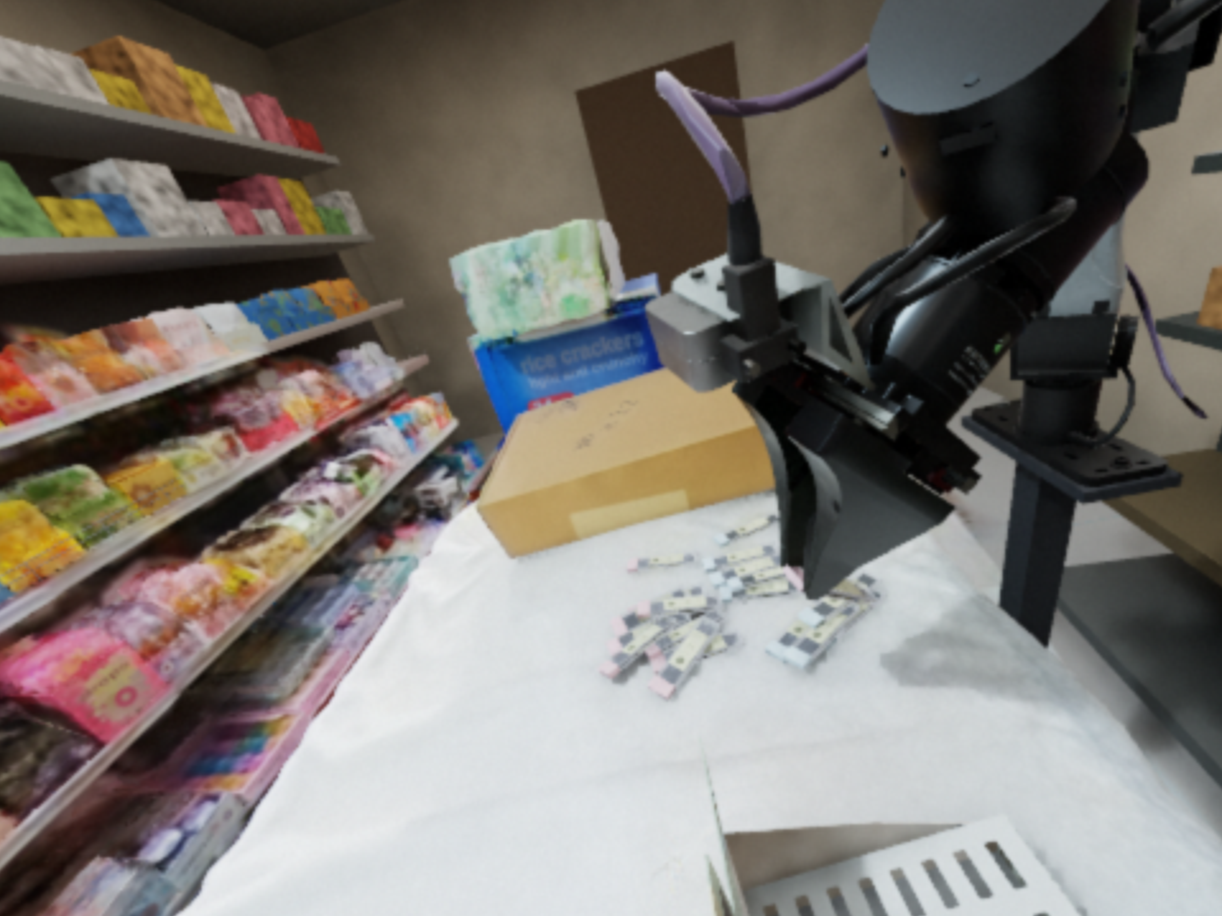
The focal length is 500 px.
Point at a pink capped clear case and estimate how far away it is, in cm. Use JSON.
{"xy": [677, 664], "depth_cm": 37.4}
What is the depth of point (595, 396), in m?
0.739
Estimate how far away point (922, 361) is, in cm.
18.9
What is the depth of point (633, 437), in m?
0.590
